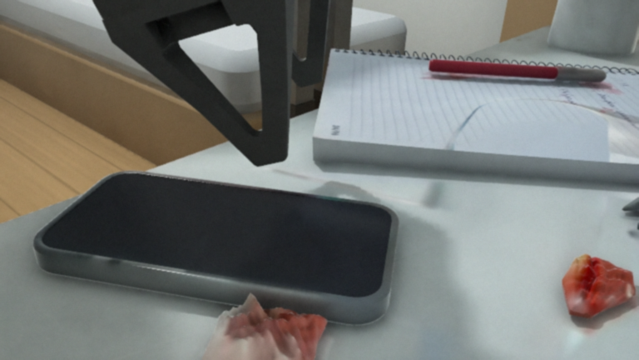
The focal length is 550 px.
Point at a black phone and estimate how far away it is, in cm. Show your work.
Position in the image: (195, 222)
Edge pixels: (50, 221), (393, 268)
Span in pixels = sqrt((393 - 50)^2 + (268 - 221)^2) = 346 px
Real span: about 15.1 cm
Depth = focal length * real span / span in pixels = 550 * 15.1 / 346 = 24.0 cm
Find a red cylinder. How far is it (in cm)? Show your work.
Position in the image: (497, 71)
Edge pixels: (428, 66), (606, 76)
Span in pixels = sqrt((606 - 428)^2 + (76 - 66)^2) = 178 px
Real span: about 14.5 cm
Depth = focal length * real span / span in pixels = 550 * 14.5 / 178 = 44.8 cm
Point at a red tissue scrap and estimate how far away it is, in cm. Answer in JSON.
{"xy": [586, 283], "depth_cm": 22.3}
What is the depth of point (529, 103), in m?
0.406
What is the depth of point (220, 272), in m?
0.215
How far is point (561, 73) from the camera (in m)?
0.444
